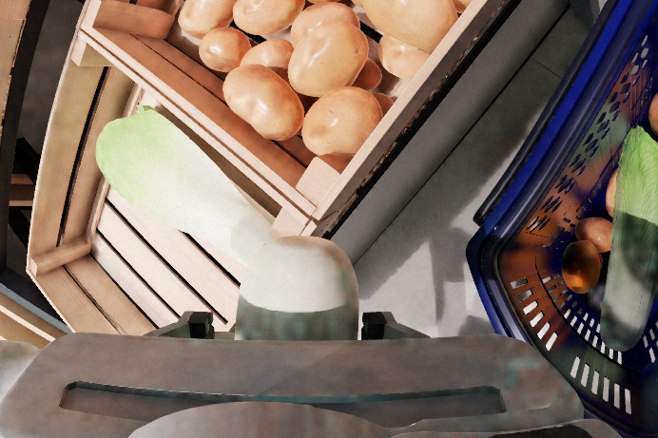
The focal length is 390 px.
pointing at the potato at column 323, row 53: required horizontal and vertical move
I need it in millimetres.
Right: 25 millimetres / up: 168 millimetres.
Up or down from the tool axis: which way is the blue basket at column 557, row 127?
Up.
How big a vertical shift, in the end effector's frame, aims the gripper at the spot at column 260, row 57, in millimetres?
Up: 183 millimetres.
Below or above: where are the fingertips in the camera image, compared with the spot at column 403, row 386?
Above.
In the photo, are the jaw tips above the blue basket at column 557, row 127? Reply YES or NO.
NO.
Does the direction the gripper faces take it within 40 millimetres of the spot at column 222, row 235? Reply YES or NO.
NO.
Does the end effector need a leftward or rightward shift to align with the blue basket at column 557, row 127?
Right.
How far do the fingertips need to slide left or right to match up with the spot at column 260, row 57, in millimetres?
Left: 33 millimetres.
